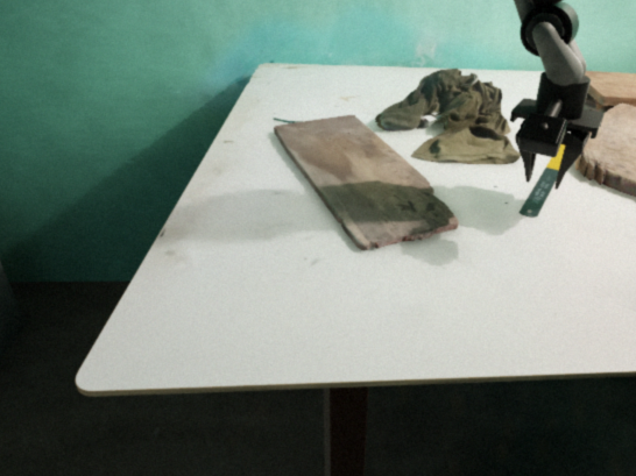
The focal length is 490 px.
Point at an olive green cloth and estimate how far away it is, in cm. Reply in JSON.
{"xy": [475, 120], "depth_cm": 85.1}
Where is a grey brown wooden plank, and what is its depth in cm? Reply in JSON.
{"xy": [330, 158], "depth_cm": 71.4}
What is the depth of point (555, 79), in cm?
56.2
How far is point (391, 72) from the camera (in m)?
1.17
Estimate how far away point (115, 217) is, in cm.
139.0
